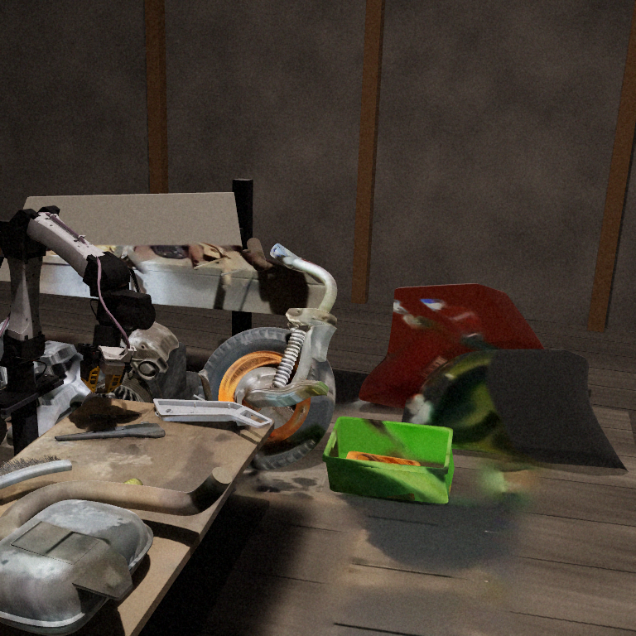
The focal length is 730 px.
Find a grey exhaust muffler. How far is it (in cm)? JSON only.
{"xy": [70, 522], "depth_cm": 107.6}
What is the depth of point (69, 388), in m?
2.17
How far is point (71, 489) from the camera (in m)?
1.22
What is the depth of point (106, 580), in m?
0.96
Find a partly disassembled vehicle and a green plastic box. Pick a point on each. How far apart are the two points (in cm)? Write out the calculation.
Partly disassembled vehicle: pixel (251, 371), depth ≈ 196.1 cm
Green plastic box: pixel (385, 481), depth ≈ 180.2 cm
Difference in the image plane ≈ 43.0 cm
Depth difference = 196.1 - 180.2 = 15.9 cm
Total distance = √(difference in the image plane² + depth difference²) = √(43.0² + 15.9²) = 45.8 cm
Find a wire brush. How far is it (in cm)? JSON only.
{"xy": [7, 470], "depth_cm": 129.4}
